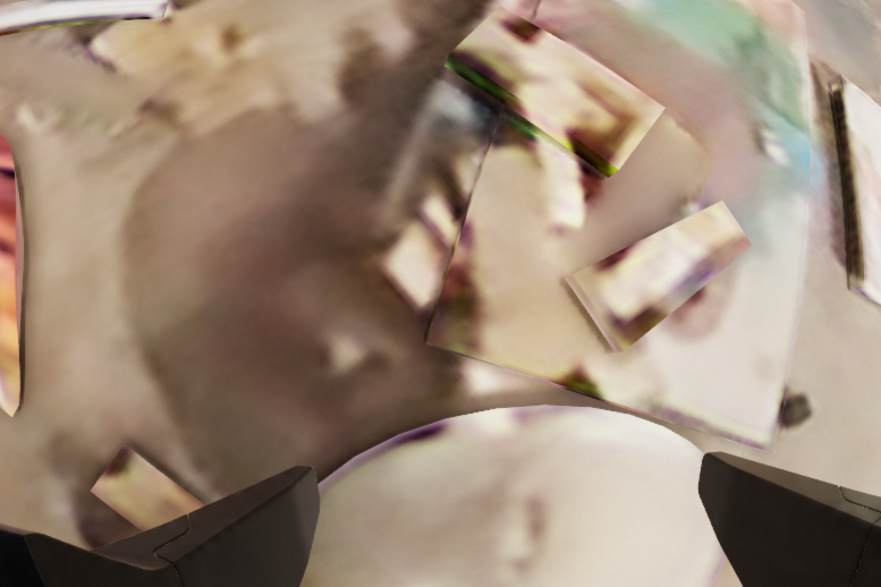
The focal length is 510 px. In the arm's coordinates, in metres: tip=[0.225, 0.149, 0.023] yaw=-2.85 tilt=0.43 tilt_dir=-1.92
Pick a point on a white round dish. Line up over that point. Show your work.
White round dish: pixel (486, 519)
Spot straight below the gripper: (419, 446)
Offset right in the image ≈ 0.034 m
Offset up in the image ≈ -0.037 m
Image right, in the arm's axes = (cos(yaw), sin(yaw)) = (cos(-2.85), sin(-2.85)) = (-0.958, -0.287)
Image up, in the arm's axes = (-sin(yaw), cos(yaw)) = (0.287, -0.958)
Move = offset right * image right + offset up * image up = 0.034 * (-0.958, -0.287) + (-0.037) * (0.287, -0.958) = (-0.043, 0.026) m
Goal = tip + move = (0.225, 0.149) + (-0.043, 0.026) = (0.182, 0.175) m
Distance to move = sqrt((-0.043)^2 + 0.026^2) = 0.050 m
Lined up before the move (within 0.02 m)? 0.050 >= 0.02, so no
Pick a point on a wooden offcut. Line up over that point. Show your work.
Wooden offcut: pixel (525, 51)
Spot straight below the gripper: (419, 446)
Offset right in the image ≈ 0.055 m
Offset up in the image ≈ 0.206 m
Image right, in the arm's axes = (cos(yaw), sin(yaw)) = (cos(-2.85), sin(-2.85)) = (-0.958, -0.287)
Image up, in the arm's axes = (-sin(yaw), cos(yaw)) = (0.287, -0.958)
Move = offset right * image right + offset up * image up = 0.055 * (-0.958, -0.287) + 0.206 * (0.287, -0.958) = (0.006, -0.213) m
Goal = tip + move = (0.225, 0.149) + (0.006, -0.213) = (0.231, -0.064) m
Distance to move = sqrt(0.006^2 + (-0.213)^2) = 0.213 m
Lined up before the move (within 0.02 m)? 0.213 >= 0.02, so no
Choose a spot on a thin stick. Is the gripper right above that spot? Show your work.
Thin stick: pixel (150, 2)
Spot straight below the gripper: (419, 446)
Offset right in the image ≈ -0.166 m
Offset up in the image ≈ 0.247 m
Image right, in the arm's axes = (cos(yaw), sin(yaw)) = (cos(-2.85), sin(-2.85)) = (-0.958, -0.287)
Image up, in the arm's axes = (-sin(yaw), cos(yaw)) = (0.287, -0.958)
Move = offset right * image right + offset up * image up = -0.166 * (-0.958, -0.287) + 0.247 * (0.287, -0.958) = (0.230, -0.189) m
Goal = tip + move = (0.225, 0.149) + (0.230, -0.189) = (0.455, -0.040) m
Distance to move = sqrt(0.230^2 + (-0.189)^2) = 0.298 m
Lined up (within 0.02 m)? 0.298 >= 0.02, so no
